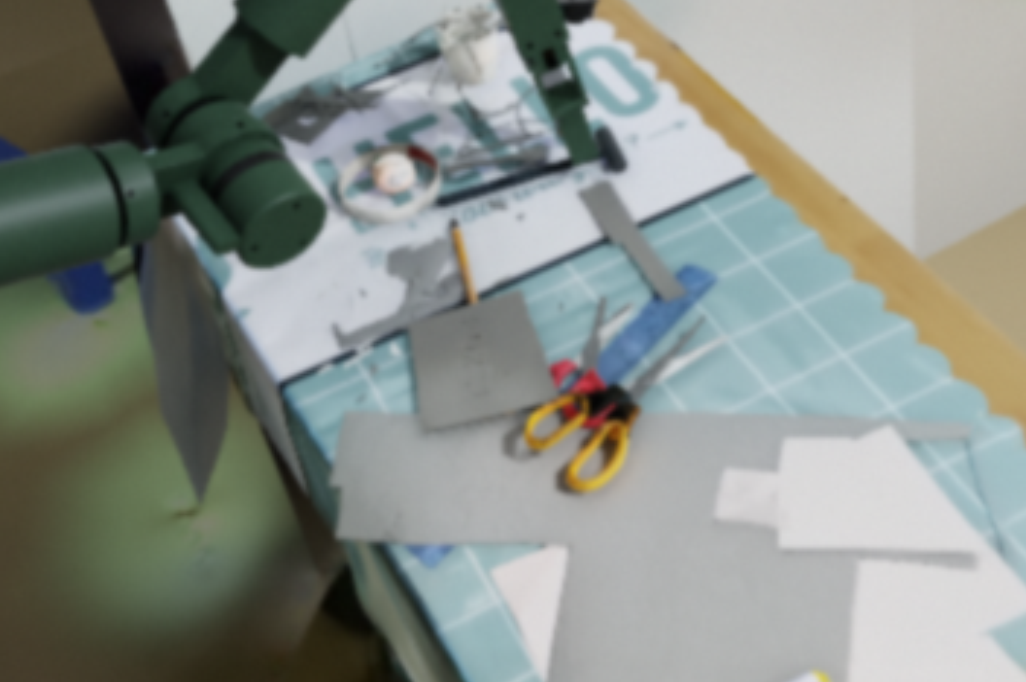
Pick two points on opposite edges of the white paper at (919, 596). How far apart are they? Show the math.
Real size ≈ 10.2 cm
Endpoints: (860, 622), (1005, 561)
Apparent size = sqrt((1005 - 860)^2 + (622 - 561)^2) = 157 px
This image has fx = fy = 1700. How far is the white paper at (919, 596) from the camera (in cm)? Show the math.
Depth = focal length * real size / apparent size = 1700 * 10.2 / 157 = 110.4 cm
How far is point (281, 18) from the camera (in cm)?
114.8
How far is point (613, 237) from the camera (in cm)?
135.4
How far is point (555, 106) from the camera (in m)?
1.327
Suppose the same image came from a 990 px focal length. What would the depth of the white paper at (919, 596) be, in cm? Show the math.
Depth = focal length * real size / apparent size = 990 * 10.2 / 157 = 64.3 cm
